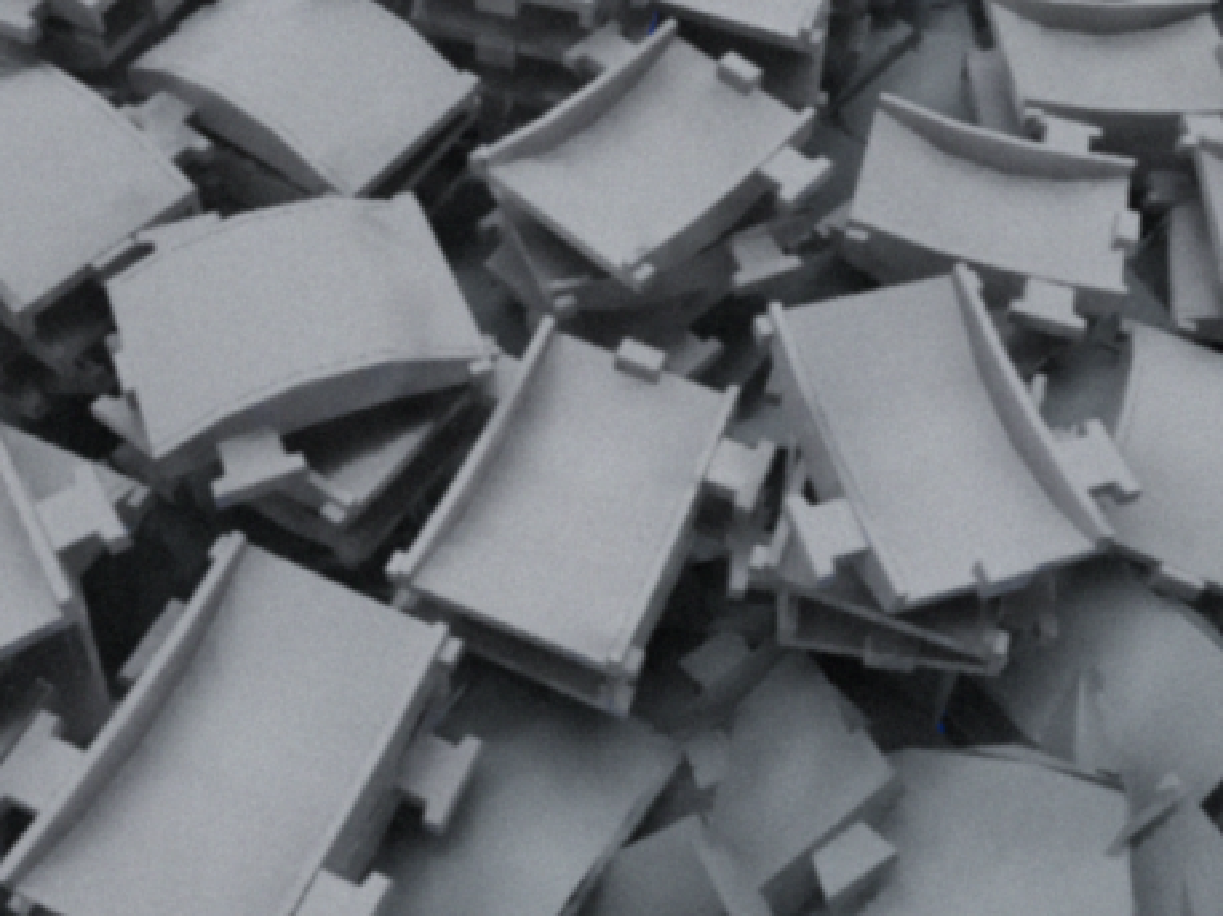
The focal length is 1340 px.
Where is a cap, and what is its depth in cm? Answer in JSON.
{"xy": [329, 132], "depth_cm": 13.6}
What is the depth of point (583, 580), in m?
0.120
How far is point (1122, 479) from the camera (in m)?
0.119
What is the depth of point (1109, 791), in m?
0.126
